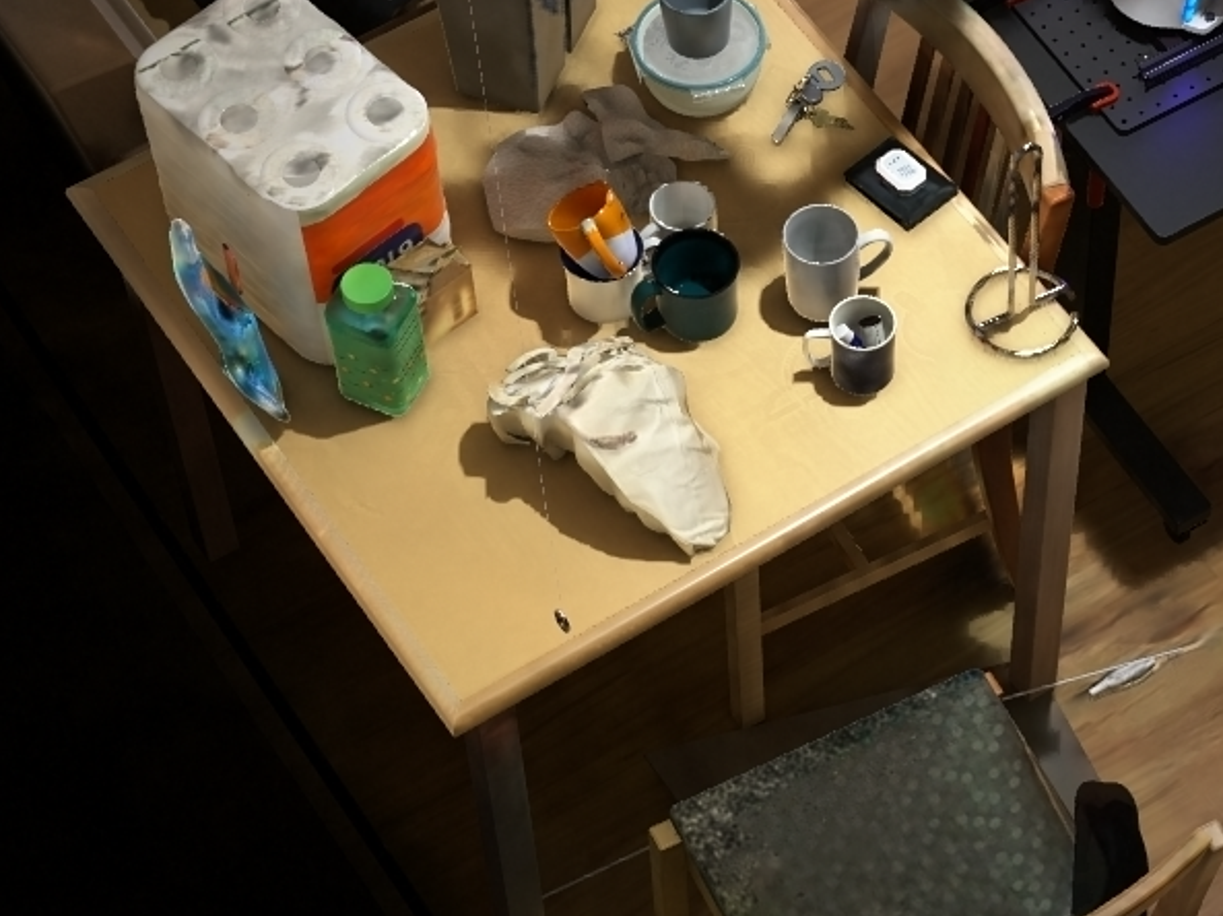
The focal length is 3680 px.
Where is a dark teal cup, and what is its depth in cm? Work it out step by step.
Location: (698, 300)
Opposite edges: (676, 337), (703, 229)
Apparent size = √((703 - 676)² + (337 - 229)²) = 111 px
Actual size ≈ 13.0 cm
Distance from the camera = focal length · actual size / apparent size = 3680 · 13.0 / 111 = 431.0 cm
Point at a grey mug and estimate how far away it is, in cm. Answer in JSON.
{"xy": [693, 21], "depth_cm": 438.5}
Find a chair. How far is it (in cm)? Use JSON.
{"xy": [951, 23], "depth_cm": 447.6}
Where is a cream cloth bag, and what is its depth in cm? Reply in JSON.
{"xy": [673, 471], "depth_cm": 414.3}
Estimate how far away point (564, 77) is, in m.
4.536
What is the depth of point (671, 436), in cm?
414.8
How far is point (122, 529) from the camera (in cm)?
509.6
